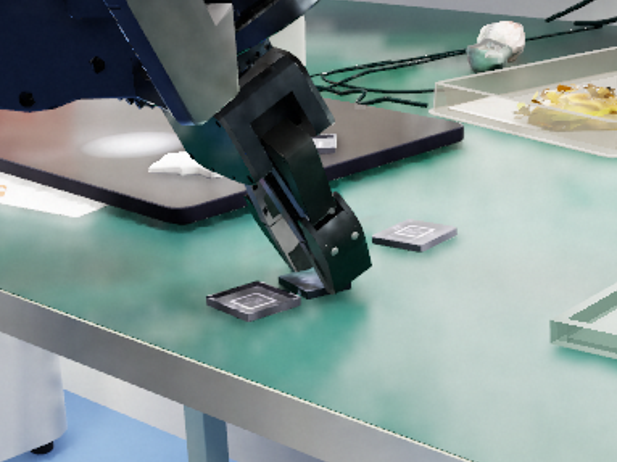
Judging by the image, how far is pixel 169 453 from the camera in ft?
8.281

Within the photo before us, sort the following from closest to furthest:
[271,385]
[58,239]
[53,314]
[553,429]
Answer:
[553,429], [271,385], [53,314], [58,239]

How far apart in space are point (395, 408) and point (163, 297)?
0.203m

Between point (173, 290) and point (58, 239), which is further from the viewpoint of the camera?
point (58, 239)

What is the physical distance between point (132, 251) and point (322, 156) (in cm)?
18.6

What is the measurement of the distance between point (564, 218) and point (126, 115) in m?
0.411

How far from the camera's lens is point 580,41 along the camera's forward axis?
1.493m

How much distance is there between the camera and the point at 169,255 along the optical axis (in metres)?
0.946

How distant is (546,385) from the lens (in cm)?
73.2

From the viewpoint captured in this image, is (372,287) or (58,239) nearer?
(372,287)

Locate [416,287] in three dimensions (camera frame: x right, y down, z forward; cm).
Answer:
(5.9, 3.1, 86.9)

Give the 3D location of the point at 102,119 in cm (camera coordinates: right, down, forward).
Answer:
(-16.0, -8.7, 123.2)

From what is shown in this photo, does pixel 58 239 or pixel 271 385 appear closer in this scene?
pixel 271 385

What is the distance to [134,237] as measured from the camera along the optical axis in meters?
0.984

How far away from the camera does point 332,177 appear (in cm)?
106.7

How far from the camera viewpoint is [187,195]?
1.014m

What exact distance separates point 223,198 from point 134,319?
0.180 m

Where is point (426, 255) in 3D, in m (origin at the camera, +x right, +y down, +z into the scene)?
(0.068, 0.014, 0.920)

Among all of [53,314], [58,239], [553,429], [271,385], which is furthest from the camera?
[58,239]

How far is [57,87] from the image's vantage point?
52.7 cm

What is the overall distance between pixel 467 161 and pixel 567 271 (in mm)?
242

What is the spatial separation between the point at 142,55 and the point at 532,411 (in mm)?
326

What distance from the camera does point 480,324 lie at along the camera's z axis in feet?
2.658
